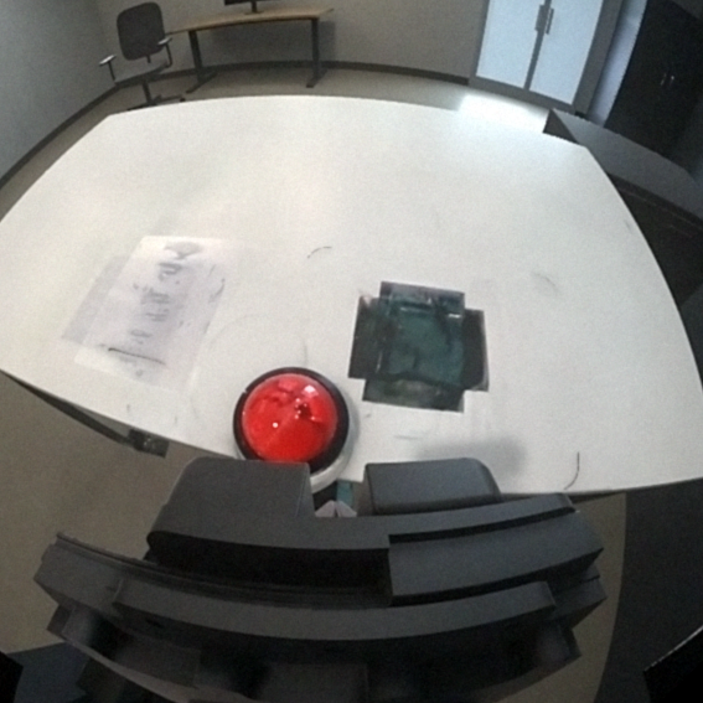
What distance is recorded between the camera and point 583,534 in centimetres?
3.5

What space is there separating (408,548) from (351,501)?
0.98 metres

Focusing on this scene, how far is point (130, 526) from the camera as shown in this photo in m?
0.86

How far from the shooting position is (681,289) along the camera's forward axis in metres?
0.99

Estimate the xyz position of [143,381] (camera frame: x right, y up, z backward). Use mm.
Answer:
(-229, -37, -333)

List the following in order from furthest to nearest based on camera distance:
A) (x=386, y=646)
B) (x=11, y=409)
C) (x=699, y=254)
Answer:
(x=11, y=409)
(x=699, y=254)
(x=386, y=646)

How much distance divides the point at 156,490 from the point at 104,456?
24.9 centimetres

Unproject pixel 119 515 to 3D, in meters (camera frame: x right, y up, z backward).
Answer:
(-0.748, -0.561, -0.873)

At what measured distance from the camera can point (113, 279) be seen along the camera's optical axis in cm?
39.9

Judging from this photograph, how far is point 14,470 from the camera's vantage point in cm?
86.3

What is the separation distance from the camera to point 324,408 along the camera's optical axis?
27.6cm

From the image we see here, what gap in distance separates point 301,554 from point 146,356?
386 millimetres

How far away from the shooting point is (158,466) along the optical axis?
3.178ft

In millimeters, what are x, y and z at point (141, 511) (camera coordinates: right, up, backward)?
(-661, -534, -891)

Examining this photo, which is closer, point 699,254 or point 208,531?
point 208,531

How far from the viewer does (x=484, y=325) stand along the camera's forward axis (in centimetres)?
38.4

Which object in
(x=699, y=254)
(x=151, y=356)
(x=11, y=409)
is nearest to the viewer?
(x=151, y=356)

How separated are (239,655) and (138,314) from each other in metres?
0.44

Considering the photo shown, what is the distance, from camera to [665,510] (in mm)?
891

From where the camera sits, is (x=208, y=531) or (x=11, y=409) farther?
(x=11, y=409)

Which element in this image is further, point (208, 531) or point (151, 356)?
point (151, 356)

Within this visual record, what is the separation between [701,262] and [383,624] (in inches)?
65.03

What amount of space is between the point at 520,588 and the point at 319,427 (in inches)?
9.64
